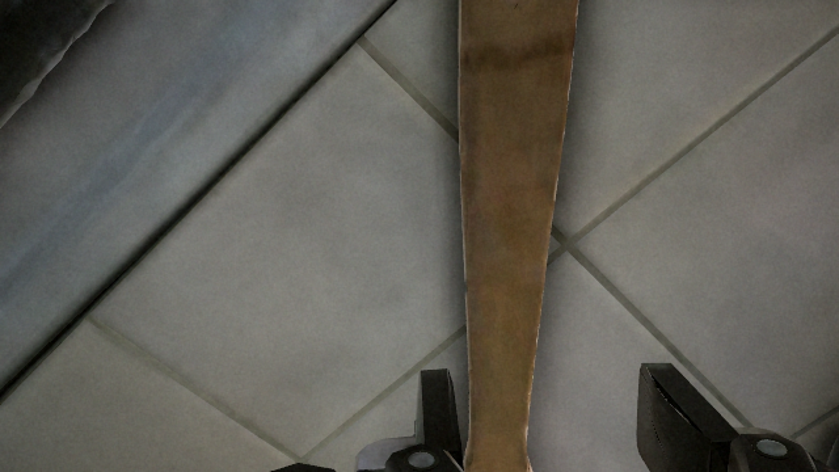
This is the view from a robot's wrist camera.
(1) In the wrist view, how should the gripper be shifted to sit in line with the wooden utensil at x=496, y=89?
Solution: That's 1.0 cm to the left and 7.0 cm up.
(2) Is the point at x=361, y=270 sitting left or right of the fingertips?
Solution: left
(3) Gripper vs the point at x=361, y=270 in the camera picture: move up or move down to point straight at it?
Solution: Up in the wrist-cam view.
(4) What's the forward offset of the wooden utensil at x=496, y=89 from the fingertips along the tool axis?
Solution: 2.3 cm.
(5) Would you say the point at x=222, y=104 is left or right of the gripper?
Solution: The answer is left.
(6) Need the left-right offset of the point at x=337, y=395 wrt the fingertips.
Solution: My estimate is 5.2 cm to the left.
